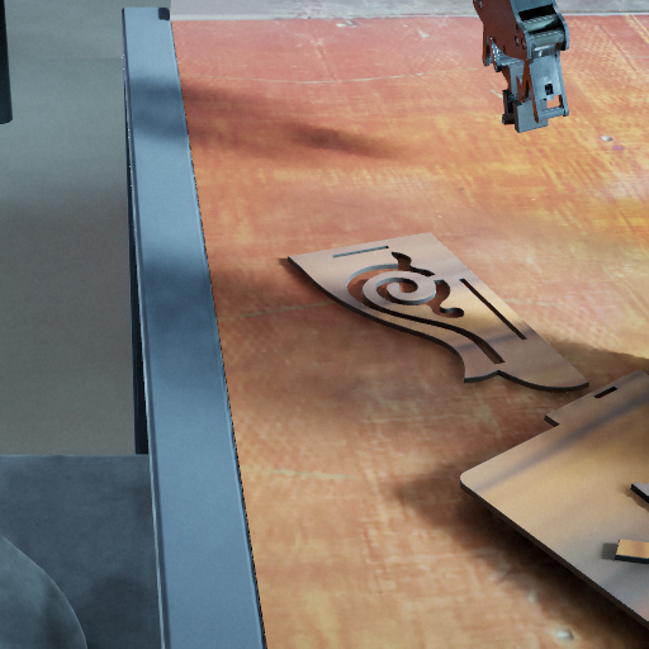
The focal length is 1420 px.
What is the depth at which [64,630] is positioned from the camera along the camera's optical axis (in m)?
0.734

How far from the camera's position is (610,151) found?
884 mm

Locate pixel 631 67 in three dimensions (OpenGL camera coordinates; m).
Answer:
(0.219, 0.183, -1.010)

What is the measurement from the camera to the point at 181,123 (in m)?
0.892

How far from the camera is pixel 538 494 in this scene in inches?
22.16

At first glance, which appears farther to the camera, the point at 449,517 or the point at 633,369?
the point at 633,369

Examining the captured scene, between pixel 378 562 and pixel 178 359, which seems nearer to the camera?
pixel 378 562

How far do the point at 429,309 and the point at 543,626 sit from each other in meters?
0.219

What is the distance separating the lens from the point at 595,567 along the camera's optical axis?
0.528m

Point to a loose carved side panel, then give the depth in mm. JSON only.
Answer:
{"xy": [531, 368], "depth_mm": 660}

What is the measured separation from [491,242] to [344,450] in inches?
8.32

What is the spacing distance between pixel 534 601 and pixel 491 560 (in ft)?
0.086

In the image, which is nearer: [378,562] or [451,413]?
[378,562]

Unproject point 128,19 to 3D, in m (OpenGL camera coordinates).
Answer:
(-0.145, 0.225, -1.050)

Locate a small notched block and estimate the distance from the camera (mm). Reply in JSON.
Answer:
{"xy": [640, 553], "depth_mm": 531}

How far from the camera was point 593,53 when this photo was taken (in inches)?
40.59

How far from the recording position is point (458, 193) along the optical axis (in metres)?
0.823

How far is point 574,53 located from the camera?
102.9cm

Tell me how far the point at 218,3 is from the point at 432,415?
54.4 cm
